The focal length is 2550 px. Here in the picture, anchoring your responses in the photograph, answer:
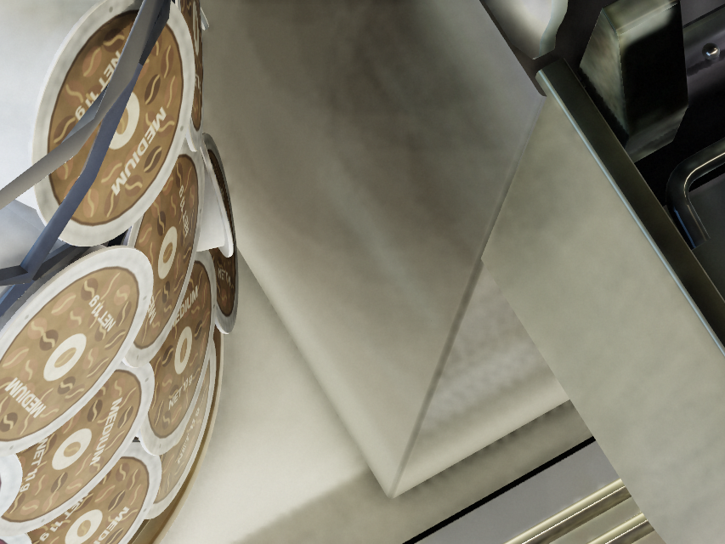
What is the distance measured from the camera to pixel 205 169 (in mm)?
564

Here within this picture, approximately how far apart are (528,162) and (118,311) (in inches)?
3.71

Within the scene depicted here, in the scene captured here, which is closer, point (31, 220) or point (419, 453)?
point (31, 220)

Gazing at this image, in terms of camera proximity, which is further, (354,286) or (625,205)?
(354,286)

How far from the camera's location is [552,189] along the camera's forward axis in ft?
1.504

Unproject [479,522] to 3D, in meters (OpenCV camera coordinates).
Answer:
(0.031, 0.066, 0.670)

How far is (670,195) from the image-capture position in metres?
0.431

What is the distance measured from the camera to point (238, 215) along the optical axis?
0.711m

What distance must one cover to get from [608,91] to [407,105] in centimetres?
8.7

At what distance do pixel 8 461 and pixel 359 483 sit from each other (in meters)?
0.209

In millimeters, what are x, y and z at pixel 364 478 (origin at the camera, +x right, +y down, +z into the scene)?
(0, 58, 715)

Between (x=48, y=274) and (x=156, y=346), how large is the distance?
73 millimetres

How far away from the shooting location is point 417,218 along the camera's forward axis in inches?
21.49

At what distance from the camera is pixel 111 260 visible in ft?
1.617

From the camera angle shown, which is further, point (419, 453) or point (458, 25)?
point (419, 453)

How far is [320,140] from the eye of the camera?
1.930ft

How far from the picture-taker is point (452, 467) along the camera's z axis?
718mm

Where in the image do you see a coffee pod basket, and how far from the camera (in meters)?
(146, 15), 0.454 meters
